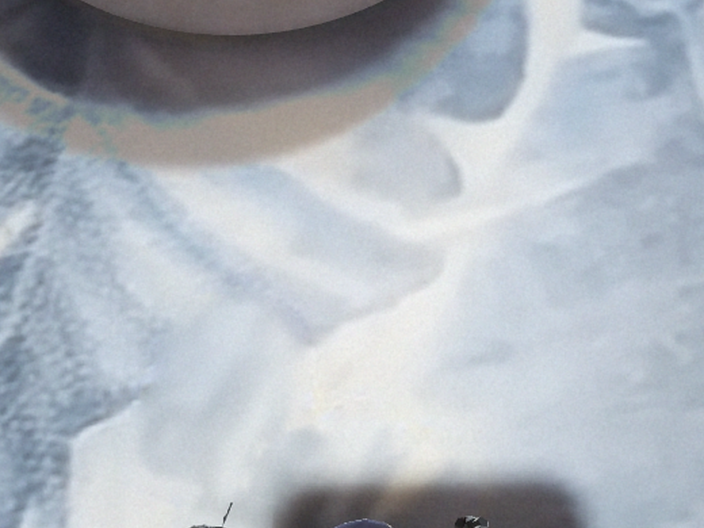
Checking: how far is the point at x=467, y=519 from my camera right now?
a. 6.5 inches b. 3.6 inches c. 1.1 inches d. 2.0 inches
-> b.
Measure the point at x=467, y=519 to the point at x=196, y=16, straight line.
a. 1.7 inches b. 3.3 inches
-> b.
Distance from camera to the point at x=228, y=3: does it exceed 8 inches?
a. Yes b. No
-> b.
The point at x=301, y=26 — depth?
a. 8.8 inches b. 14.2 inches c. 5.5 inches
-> c.
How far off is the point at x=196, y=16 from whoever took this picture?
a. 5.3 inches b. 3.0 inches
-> a.
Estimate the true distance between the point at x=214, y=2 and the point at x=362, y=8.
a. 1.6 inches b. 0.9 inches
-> b.
